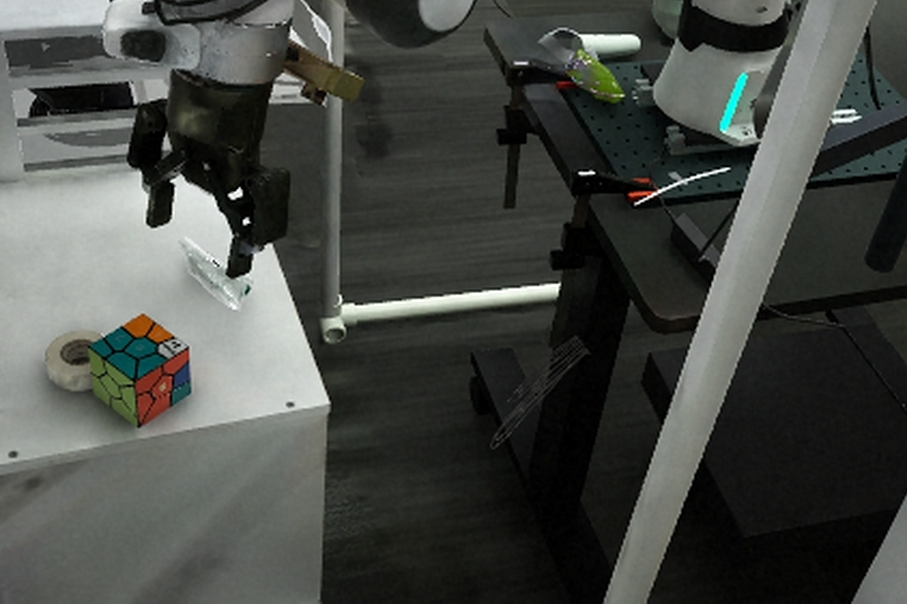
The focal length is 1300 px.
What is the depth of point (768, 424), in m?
2.084
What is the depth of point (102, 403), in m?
1.094
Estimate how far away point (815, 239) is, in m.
1.491
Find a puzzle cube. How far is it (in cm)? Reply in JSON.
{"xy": [140, 385], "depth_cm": 104.9}
